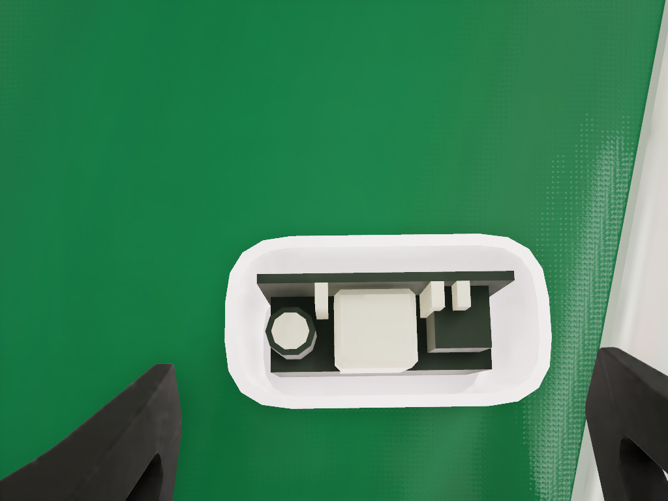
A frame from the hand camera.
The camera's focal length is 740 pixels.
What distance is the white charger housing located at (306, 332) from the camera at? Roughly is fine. 0.12 m
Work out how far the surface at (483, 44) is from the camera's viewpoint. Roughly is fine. 0.17 m
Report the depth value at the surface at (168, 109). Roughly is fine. 0.17 m
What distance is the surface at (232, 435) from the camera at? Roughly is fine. 0.15 m
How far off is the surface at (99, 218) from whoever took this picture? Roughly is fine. 0.16 m
